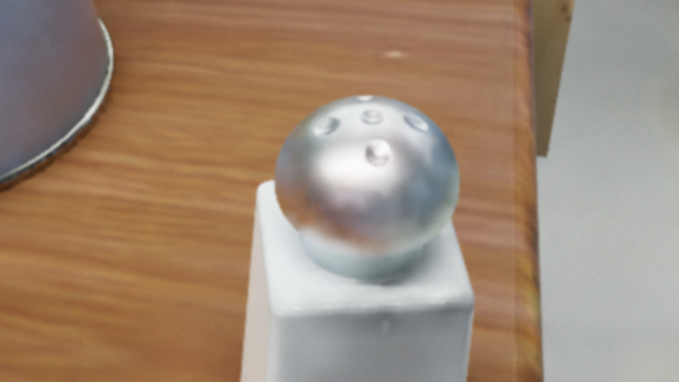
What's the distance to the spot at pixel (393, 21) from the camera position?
about 32.8cm
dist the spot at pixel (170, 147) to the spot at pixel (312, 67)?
about 5.0cm
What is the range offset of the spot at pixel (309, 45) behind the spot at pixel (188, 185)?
about 4.8cm
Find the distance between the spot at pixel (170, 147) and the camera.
about 28.0cm
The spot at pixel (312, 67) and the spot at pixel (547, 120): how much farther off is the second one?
about 15.3cm
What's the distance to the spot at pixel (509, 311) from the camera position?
about 24.4cm
